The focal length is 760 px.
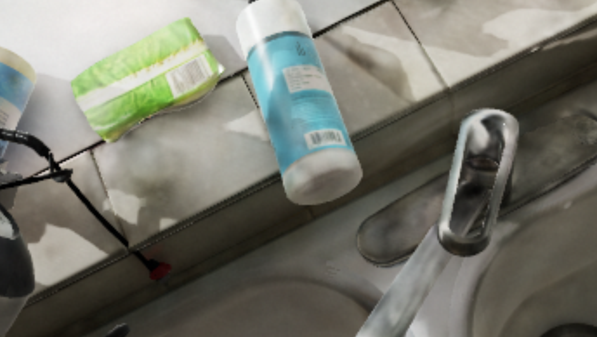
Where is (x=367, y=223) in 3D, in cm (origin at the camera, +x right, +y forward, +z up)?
(6.4, 70.1, -5.1)

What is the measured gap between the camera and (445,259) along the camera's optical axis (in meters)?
0.564

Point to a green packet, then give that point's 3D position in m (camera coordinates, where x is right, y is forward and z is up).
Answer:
(117, 89), at (-0.165, 0.696, 0.072)

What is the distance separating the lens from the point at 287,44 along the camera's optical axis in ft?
2.071

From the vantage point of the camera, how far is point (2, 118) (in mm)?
678

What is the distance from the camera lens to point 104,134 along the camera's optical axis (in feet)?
2.242

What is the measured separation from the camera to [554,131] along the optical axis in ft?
2.301

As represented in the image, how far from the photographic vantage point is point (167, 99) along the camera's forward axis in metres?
0.681

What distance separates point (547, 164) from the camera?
689 mm

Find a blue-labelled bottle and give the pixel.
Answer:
(294,98)

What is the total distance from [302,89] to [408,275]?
173mm

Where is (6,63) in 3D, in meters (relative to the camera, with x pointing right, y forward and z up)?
(-0.259, 0.681, 0.093)

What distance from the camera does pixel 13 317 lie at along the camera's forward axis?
0.399m
